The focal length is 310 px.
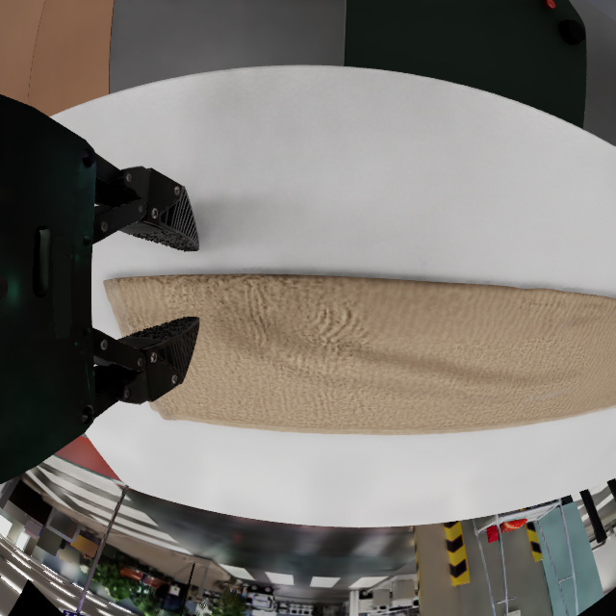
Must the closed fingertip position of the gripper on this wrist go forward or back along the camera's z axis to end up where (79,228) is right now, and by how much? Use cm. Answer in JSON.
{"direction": "back", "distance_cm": 13.6}

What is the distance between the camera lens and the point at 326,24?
0.629 m

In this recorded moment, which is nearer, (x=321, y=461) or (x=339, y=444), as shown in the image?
(x=339, y=444)

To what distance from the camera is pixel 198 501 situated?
430 mm

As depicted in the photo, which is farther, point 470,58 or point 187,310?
point 470,58

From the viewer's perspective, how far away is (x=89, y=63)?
0.656 metres

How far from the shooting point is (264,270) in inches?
7.96

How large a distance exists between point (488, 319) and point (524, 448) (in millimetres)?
243

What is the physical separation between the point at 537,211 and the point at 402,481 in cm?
33.9

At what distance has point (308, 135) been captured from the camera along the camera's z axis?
0.510 ft

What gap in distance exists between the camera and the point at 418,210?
17.3 centimetres

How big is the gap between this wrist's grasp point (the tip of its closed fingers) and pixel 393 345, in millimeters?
148

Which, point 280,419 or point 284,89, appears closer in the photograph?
point 284,89

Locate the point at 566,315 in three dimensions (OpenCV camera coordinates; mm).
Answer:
(215, 6, 192)

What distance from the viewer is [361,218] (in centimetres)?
17.9

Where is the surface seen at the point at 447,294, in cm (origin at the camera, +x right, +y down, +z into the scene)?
(9.5, -0.9, 19.4)

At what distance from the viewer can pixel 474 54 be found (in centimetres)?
41.4

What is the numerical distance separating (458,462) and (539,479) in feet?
0.743

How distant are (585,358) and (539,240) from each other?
0.154m

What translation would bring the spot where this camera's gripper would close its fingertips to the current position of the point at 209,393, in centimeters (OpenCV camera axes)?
(-1.3, 9.4, 6.5)

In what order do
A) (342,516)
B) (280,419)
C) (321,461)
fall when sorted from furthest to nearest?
(342,516) > (321,461) > (280,419)

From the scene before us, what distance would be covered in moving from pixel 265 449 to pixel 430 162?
1.017ft

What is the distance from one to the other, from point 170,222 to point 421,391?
0.732 feet

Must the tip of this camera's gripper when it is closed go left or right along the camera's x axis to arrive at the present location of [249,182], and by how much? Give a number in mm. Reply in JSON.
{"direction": "right", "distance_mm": 42}

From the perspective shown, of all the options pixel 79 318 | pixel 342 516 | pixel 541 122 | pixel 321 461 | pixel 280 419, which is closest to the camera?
pixel 79 318

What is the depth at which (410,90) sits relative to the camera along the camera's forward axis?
0.446 feet

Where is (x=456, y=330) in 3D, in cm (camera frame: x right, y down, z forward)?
(11.0, 1.7, 20.9)
